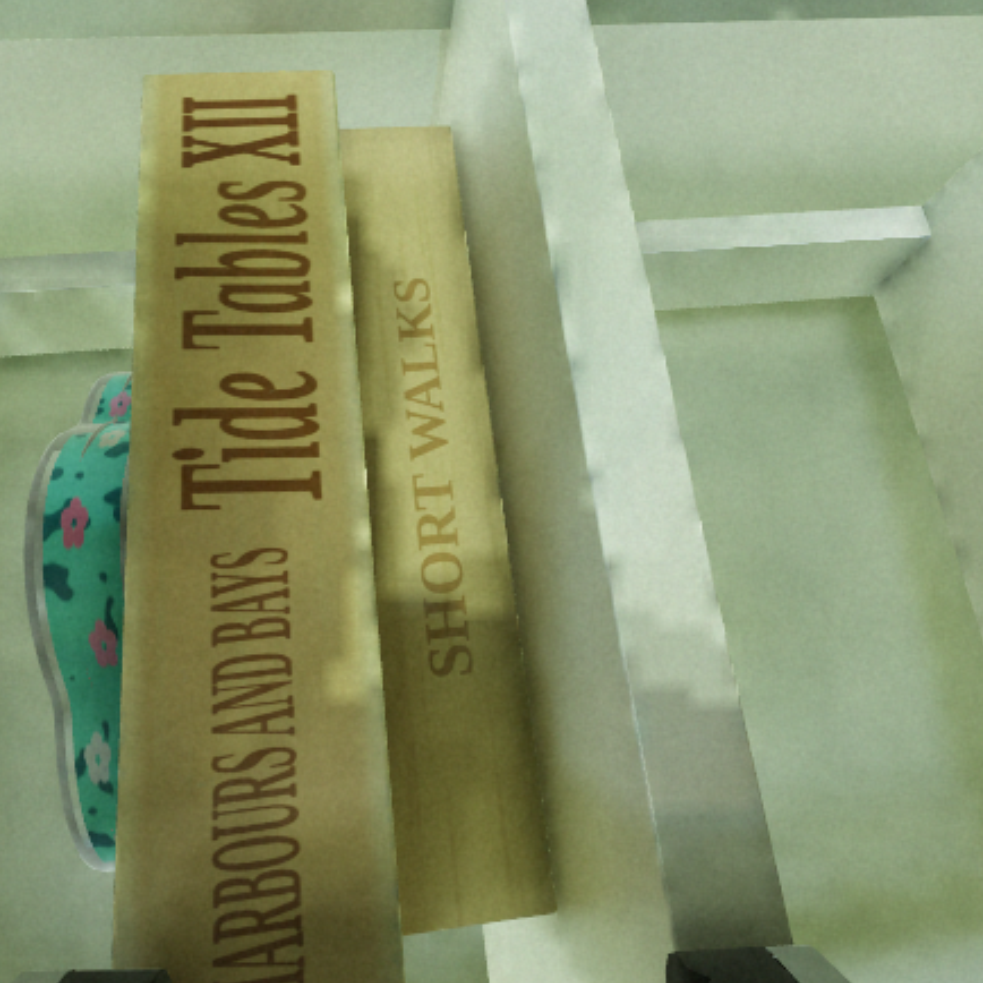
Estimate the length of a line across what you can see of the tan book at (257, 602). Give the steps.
Actual span ≈ 4.0 cm
Opposite edges: (124, 613), (375, 594)
Apparent span = √((375 - 124)² + (613 - 594)²) = 252 px
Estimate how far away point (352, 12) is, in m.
0.186
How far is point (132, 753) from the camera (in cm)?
10.8
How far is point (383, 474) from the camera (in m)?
0.174
